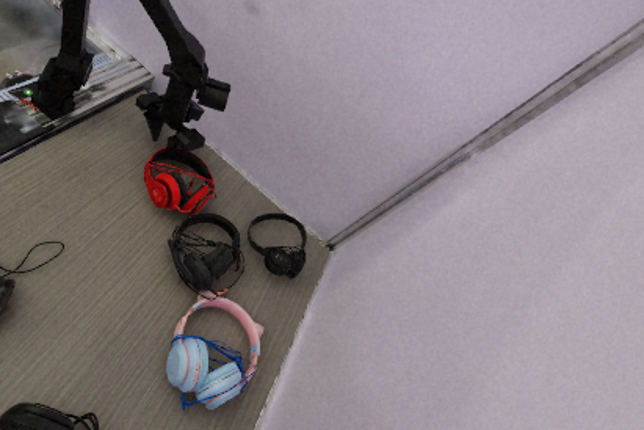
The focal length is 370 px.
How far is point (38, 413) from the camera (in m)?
0.494
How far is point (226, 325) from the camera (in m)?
0.806
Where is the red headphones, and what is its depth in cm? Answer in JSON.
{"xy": [168, 193], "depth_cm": 81.9}
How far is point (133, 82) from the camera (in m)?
1.048
